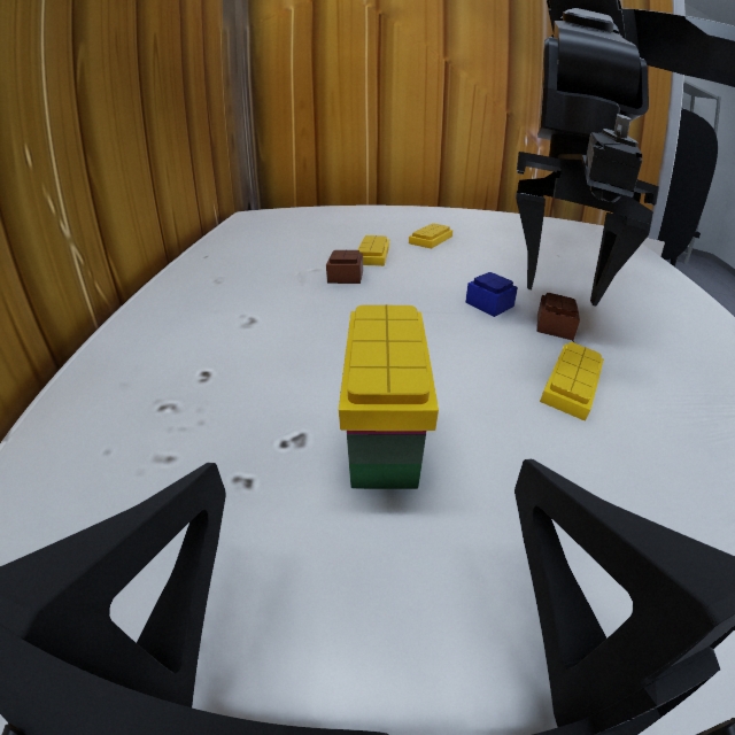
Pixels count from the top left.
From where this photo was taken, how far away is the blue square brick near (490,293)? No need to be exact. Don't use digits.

twenty-nine centimetres

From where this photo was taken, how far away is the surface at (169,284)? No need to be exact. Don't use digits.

thirty-seven centimetres

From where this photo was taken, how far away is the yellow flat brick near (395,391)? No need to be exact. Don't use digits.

twelve centimetres

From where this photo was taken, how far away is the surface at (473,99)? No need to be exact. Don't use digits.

fifty-four centimetres

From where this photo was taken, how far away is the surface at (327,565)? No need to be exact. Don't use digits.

fourteen centimetres

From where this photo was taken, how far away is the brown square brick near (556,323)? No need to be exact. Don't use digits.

twenty-seven centimetres

